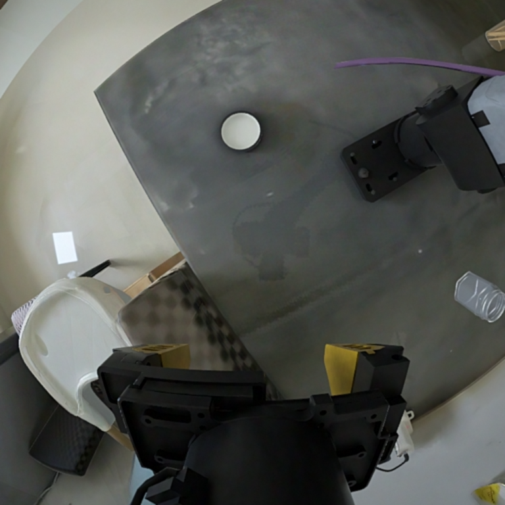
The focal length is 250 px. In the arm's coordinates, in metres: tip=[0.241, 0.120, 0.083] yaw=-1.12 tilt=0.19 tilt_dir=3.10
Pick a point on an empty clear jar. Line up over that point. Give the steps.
Empty clear jar: pixel (483, 293)
Where the gripper would land: (266, 282)
Error right in the image ≈ 0.295 m
Error up in the image ≈ 0.004 m
Image right, in the arm's axes = (cos(yaw), sin(yaw)) = (cos(-1.12), sin(-1.12)) = (0.436, -0.900)
Image up, in the arm's axes = (-sin(yaw), cos(yaw)) = (0.900, 0.436)
Move = error right × image right + error up × image up = 0.295 × (0.436, -0.900) + 0.004 × (0.900, 0.436) = (0.132, -0.264) m
Target = tip + move = (0.241, 0.120) + (0.132, -0.264) = (0.373, -0.144) m
Distance to move = √(0.132² + (-0.264)²) = 0.295 m
Lined up before moving (within 0.02 m)? 0.295 ≥ 0.02, so no
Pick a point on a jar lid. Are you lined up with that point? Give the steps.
Jar lid: pixel (241, 137)
Where the gripper would land: (266, 282)
Error right in the image ≈ -0.030 m
Error up in the image ≈ 0.178 m
Image right, in the arm's axes = (cos(yaw), sin(yaw)) = (cos(-1.12), sin(-1.12)) = (0.436, -0.900)
Image up, in the arm's axes = (-sin(yaw), cos(yaw)) = (0.900, 0.436)
Move = error right × image right + error up × image up = -0.030 × (0.436, -0.900) + 0.178 × (0.900, 0.436) = (0.147, 0.105) m
Target = tip + move = (0.241, 0.120) + (0.147, 0.105) = (0.388, 0.225) m
Distance to move = √(0.147² + 0.105²) = 0.181 m
Lined up (within 0.02 m)? 0.181 ≥ 0.02, so no
